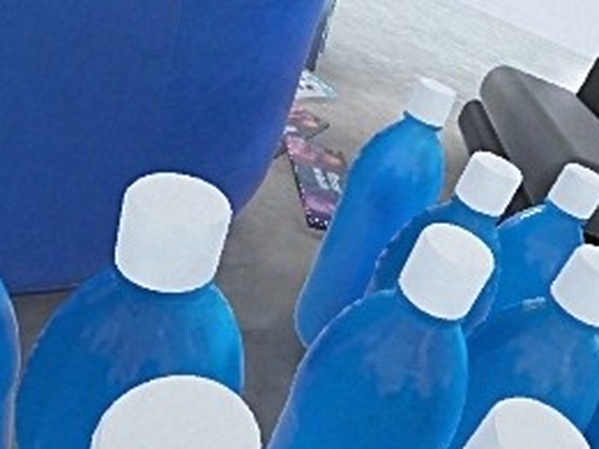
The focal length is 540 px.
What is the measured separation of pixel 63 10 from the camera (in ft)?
1.064

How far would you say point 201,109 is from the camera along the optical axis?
1.346 ft

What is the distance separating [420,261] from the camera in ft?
0.649

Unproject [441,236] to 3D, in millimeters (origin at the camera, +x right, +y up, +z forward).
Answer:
(57, -4, 202)

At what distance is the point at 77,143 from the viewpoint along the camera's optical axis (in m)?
0.376

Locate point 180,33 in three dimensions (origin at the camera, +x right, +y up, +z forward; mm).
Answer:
(-68, 122, 362)

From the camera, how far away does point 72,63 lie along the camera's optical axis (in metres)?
0.344

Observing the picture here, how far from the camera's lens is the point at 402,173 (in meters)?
0.390

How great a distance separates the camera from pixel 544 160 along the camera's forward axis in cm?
63.0

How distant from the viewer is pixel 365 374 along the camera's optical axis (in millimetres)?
209

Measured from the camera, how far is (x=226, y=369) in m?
0.196
